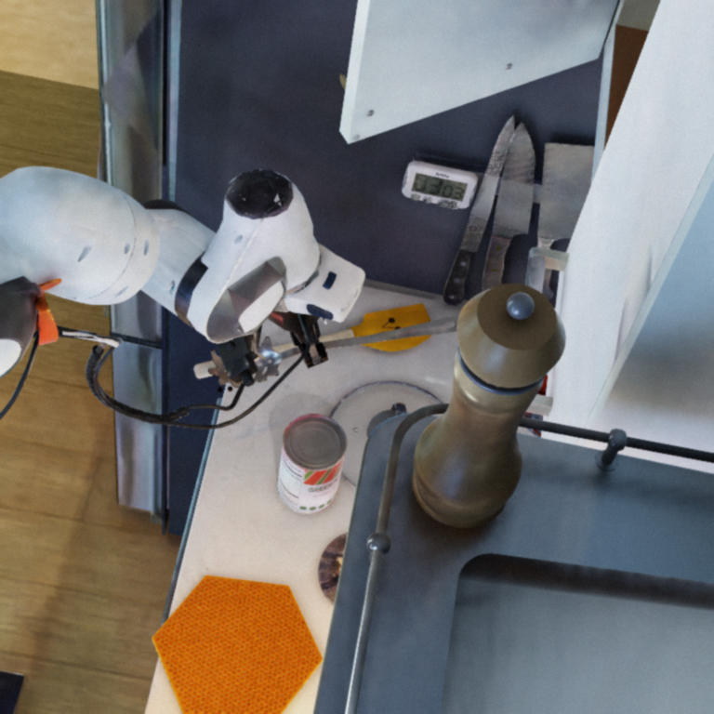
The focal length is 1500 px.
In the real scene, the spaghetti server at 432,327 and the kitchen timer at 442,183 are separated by 0.22 meters, point to point.
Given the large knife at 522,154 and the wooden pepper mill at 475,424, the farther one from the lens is the large knife.
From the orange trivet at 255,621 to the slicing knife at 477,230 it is 0.55 meters.
